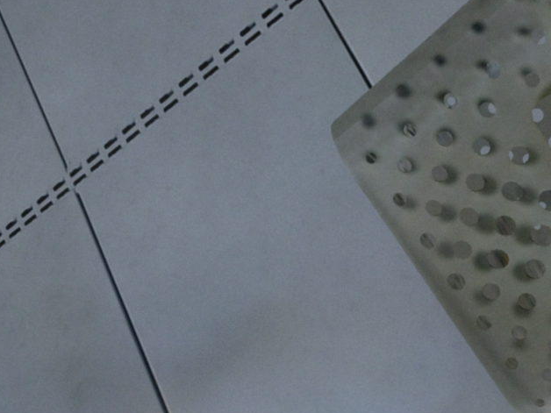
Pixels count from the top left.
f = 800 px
- measured depth of pixel [537, 2]: 9.3 inches
- pixel [471, 65] depth (from camera): 9.7 inches
- depth of pixel [418, 53]: 10.3 inches
- pixel [471, 65] distance from pixel [371, 154]: 2.3 inches
- direct distance pixel [376, 133]–pixel [418, 53]: 1.2 inches
- pixel [376, 133] depth: 10.3 inches
- depth to pixel [531, 222]: 9.8 inches
